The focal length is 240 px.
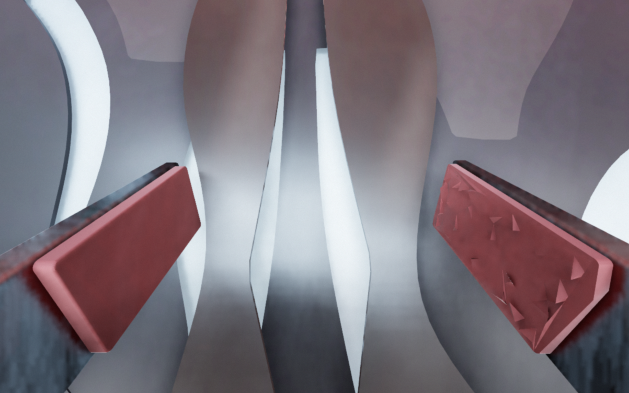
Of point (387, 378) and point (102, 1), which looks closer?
point (387, 378)

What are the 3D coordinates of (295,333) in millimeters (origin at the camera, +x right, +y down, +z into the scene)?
(-7, 49, 86)

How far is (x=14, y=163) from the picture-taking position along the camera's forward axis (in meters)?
0.090

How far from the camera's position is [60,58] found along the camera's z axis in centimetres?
9.6

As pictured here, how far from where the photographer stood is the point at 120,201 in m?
0.050

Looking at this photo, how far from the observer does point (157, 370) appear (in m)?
0.084

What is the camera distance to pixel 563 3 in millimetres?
103

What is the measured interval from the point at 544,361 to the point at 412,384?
54mm

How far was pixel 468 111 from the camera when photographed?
0.319 feet

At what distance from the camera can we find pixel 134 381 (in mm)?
83

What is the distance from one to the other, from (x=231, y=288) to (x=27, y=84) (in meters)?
0.114

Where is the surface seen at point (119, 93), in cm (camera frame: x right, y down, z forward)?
(-7.7, -4.1, 9.5)

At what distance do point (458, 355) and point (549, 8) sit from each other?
0.460 ft

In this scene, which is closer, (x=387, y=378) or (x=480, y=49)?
(x=387, y=378)

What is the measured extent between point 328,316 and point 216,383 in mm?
40

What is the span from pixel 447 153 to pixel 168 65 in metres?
0.115

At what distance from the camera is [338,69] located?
0.088 meters

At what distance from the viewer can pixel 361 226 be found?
9.4cm

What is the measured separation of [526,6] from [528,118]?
47 mm

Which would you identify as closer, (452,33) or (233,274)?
(233,274)

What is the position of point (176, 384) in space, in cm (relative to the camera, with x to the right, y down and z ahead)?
(-4.2, 5.7, 7.2)
